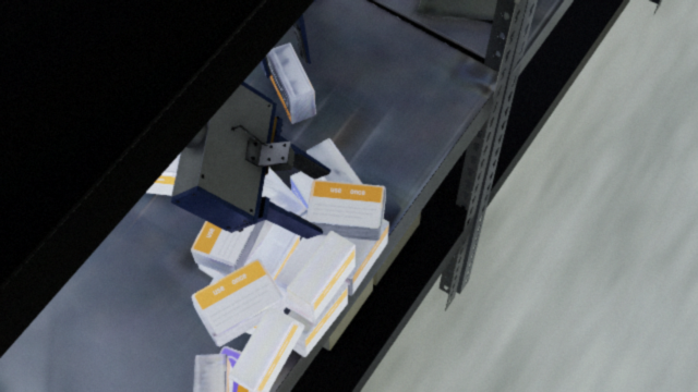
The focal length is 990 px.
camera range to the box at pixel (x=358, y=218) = 113 cm
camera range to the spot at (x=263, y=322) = 105 cm
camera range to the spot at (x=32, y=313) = 56 cm
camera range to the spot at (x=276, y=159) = 105 cm
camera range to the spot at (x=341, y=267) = 108 cm
